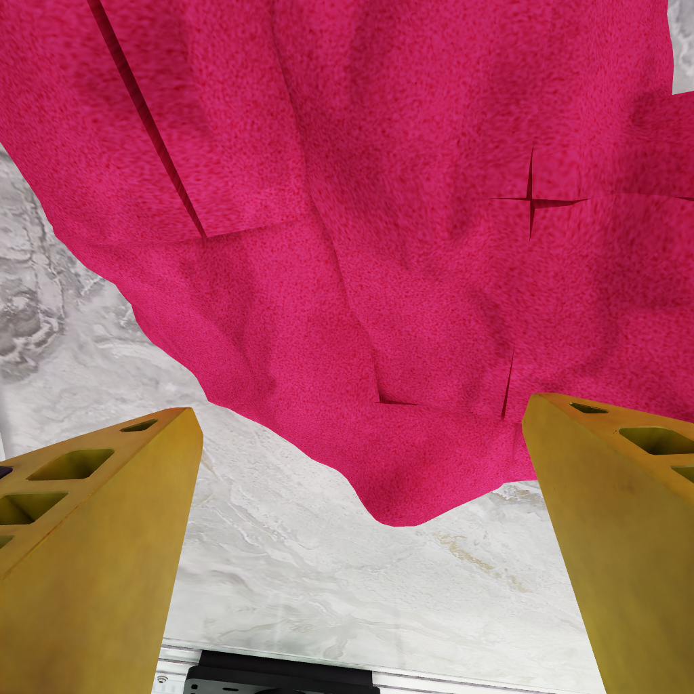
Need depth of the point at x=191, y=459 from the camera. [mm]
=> 93
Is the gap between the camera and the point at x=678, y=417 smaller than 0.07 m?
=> no
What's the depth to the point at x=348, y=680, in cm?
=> 39.3
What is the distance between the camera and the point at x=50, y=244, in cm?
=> 18.4
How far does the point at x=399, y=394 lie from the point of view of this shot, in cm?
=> 13.8
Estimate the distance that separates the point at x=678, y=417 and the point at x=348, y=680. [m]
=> 0.455
